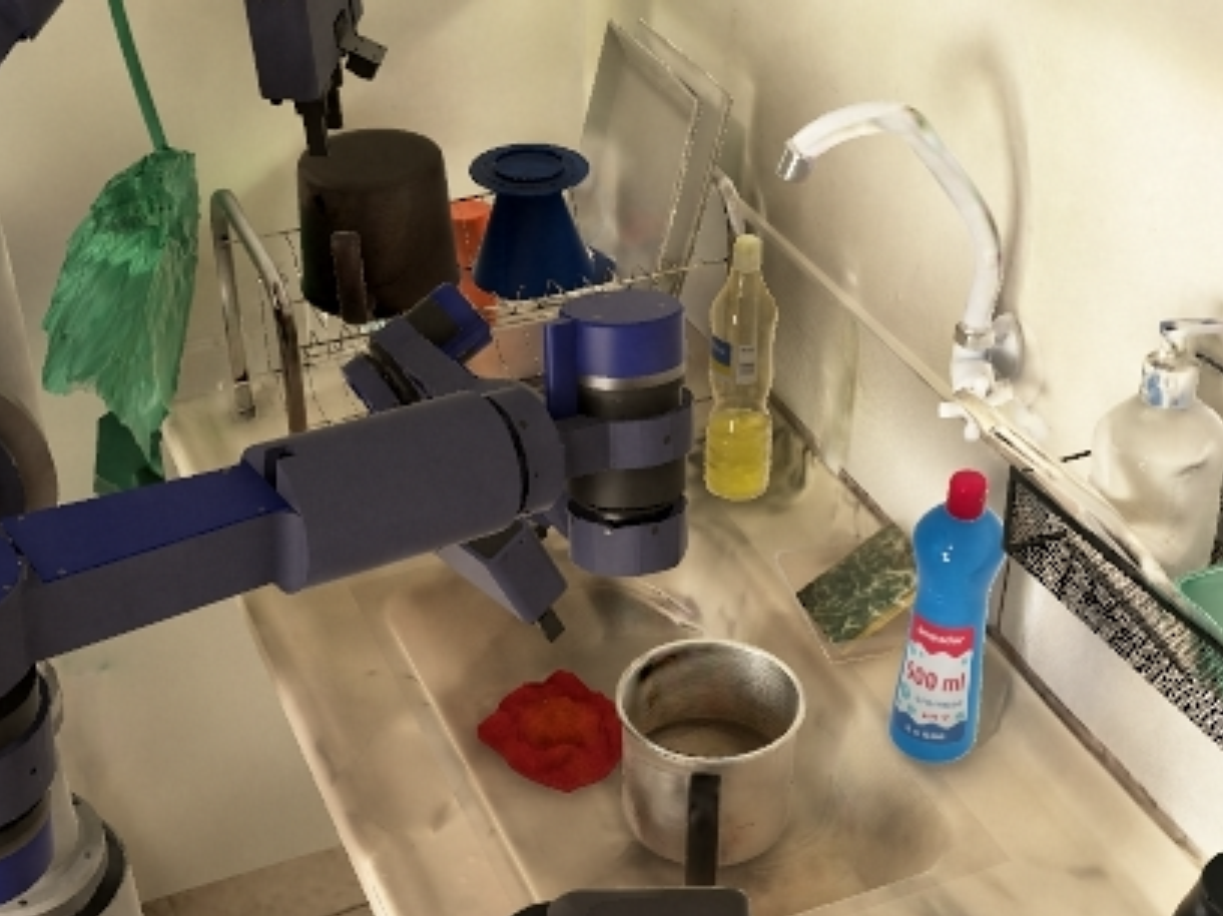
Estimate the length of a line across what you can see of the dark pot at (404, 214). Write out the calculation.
Actual size ≈ 13.4 cm
Opposite edges: (301, 230), (453, 224)
Size in the image = sqrt((453 - 301)^2 + (230 - 224)^2) = 152 px
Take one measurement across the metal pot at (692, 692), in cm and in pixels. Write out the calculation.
Actual size ≈ 13.7 cm
Opposite edges: (622, 761), (793, 761)
Size in the image = 793 - 622 = 171 px
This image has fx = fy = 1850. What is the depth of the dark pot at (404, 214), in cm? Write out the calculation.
Distance from the camera = focal length * actual size / size in the image = 1850 * 13.4 / 152 = 163.1 cm
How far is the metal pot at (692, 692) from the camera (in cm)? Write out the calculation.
Distance from the camera = focal length * actual size / size in the image = 1850 * 13.7 / 171 = 148.2 cm
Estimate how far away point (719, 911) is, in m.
1.230
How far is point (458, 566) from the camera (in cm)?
144.2
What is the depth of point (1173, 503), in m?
1.128
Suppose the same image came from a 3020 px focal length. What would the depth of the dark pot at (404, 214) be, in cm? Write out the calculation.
Distance from the camera = focal length * actual size / size in the image = 3020 * 13.4 / 152 = 266.2 cm
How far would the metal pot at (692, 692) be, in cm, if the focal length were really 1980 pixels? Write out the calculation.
Distance from the camera = focal length * actual size / size in the image = 1980 * 13.7 / 171 = 158.6 cm
